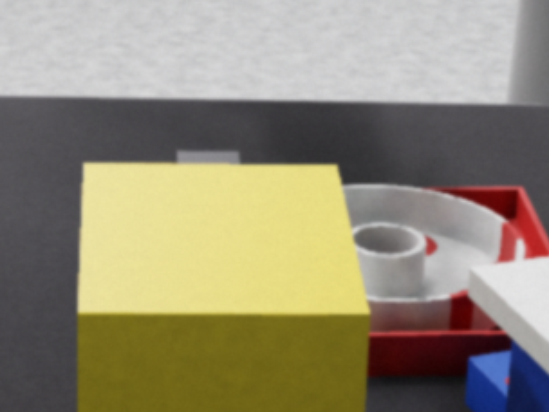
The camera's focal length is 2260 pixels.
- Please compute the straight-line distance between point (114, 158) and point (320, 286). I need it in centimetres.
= 43.1
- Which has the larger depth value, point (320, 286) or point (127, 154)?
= point (127, 154)
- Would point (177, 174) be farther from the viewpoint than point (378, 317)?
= no
